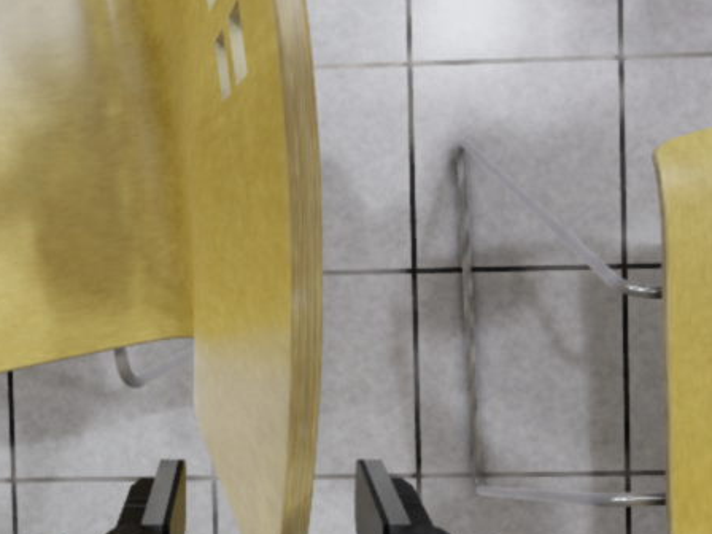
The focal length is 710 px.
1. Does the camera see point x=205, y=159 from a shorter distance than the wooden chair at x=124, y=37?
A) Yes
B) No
A) Yes
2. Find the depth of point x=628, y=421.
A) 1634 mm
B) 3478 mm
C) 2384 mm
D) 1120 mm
D) 1120 mm
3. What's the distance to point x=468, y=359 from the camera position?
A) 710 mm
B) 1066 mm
B) 1066 mm
